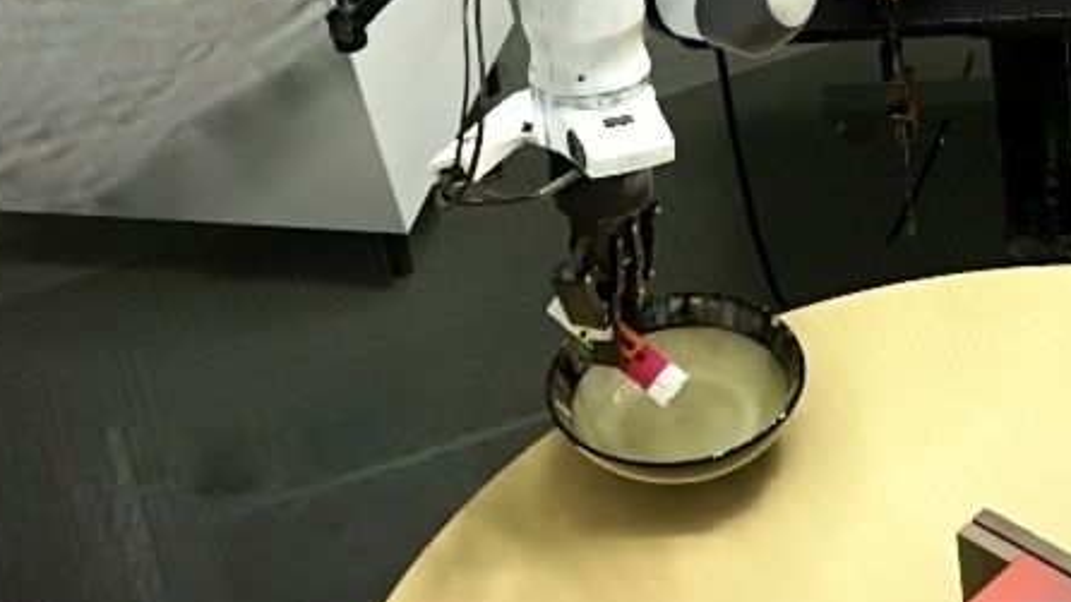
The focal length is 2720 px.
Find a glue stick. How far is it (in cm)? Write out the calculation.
Location: (644, 360)
Endpoints: (621, 347), (676, 392)
Span in pixels = √((676 − 621)² + (392 − 347)²) = 71 px
Real span ≈ 5.2 cm
Depth = focal length × real span / span in pixels = 2720 × 5.2 / 71 = 199.2 cm
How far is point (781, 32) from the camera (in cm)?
191.2
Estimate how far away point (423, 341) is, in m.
3.407
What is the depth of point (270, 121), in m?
3.393
